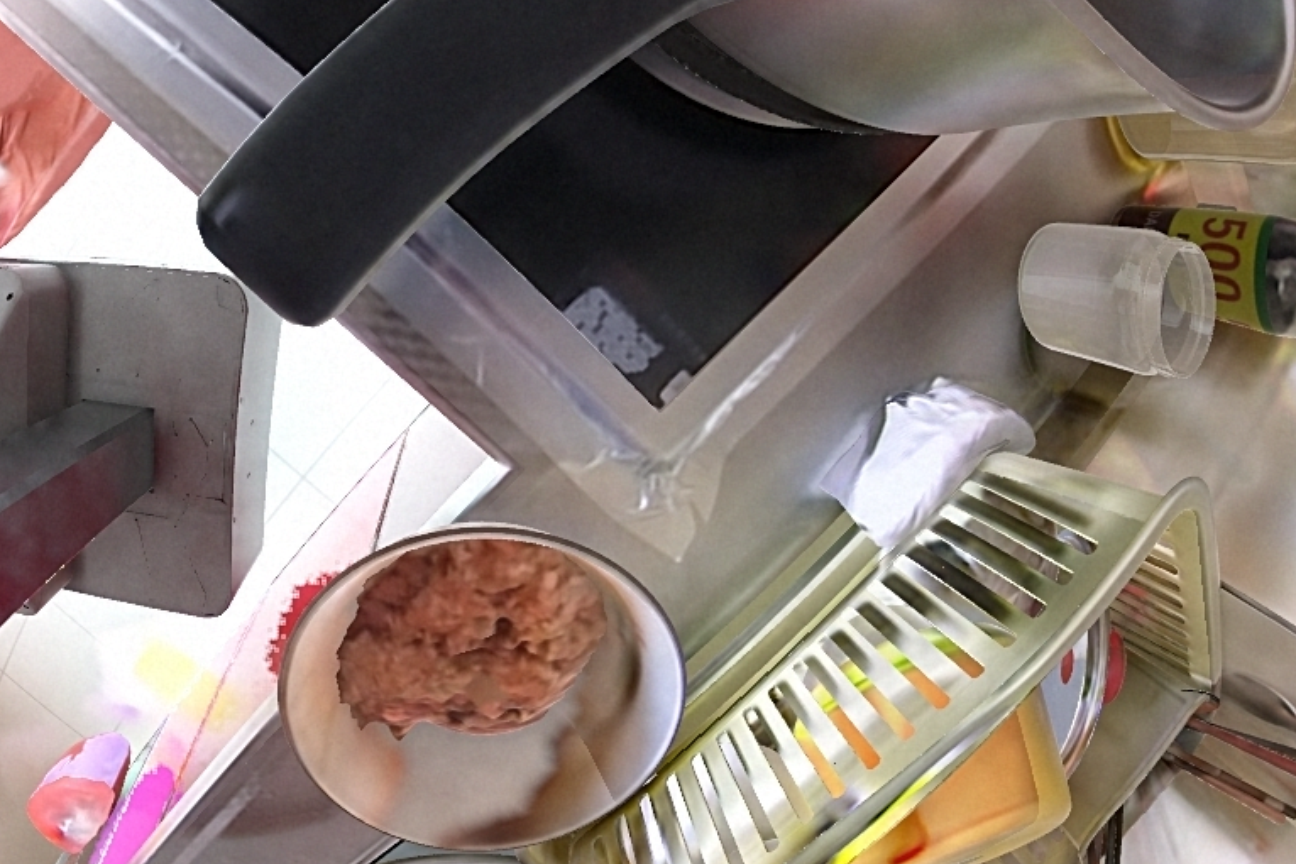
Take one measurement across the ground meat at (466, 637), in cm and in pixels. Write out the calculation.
Physical size ≈ 14.1 cm
Endpoints: (340, 644), (605, 630)
Size in pixels = sqrt((605 - 340)^2 + (644 - 630)^2) = 265 px
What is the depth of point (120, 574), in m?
0.821
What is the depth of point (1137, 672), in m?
0.314
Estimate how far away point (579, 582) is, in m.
0.329
